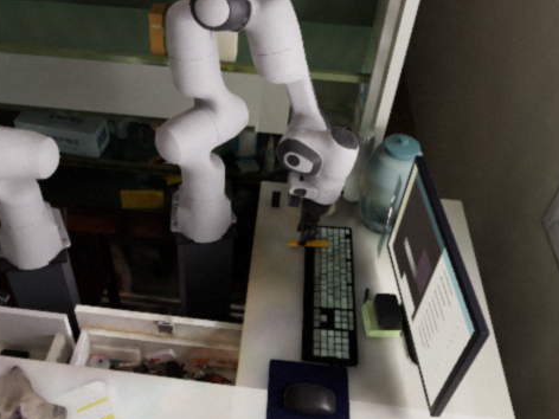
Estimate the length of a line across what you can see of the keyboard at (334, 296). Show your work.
Real span ≈ 12.8 cm
Edges: (303, 295), (355, 297)
Span in the image = √((355 − 303)² + (297 − 295)²) = 52 px
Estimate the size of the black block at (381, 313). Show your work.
Real span ≈ 10.1 cm
Edges: (381, 293), (381, 337)
Span in the image = 337 − 293 = 44 px
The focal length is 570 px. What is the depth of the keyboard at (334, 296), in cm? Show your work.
Distance = focal length × real span / span in the image = 570 × 12.8 / 52 = 140.3 cm
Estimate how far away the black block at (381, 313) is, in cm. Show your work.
Distance = focal length × real span / span in the image = 570 × 10.1 / 44 = 130.8 cm
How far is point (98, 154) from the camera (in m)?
1.912
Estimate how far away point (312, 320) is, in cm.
136.9
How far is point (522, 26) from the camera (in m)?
1.876
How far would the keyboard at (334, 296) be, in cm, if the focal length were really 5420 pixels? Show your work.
Distance = focal length × real span / span in the image = 5420 × 12.8 / 52 = 1334.2 cm
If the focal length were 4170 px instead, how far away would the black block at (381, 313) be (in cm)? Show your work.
Distance = focal length × real span / span in the image = 4170 × 10.1 / 44 = 957.2 cm
